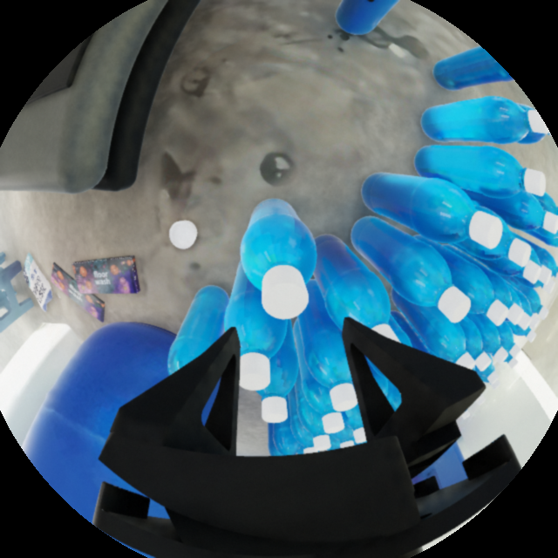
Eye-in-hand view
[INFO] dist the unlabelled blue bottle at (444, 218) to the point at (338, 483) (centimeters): 22.8
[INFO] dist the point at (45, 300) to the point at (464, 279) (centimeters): 109.6
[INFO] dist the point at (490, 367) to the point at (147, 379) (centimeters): 82.9
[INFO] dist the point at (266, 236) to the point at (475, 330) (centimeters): 43.3
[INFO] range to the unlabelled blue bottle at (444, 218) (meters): 0.161
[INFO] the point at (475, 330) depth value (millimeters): 281
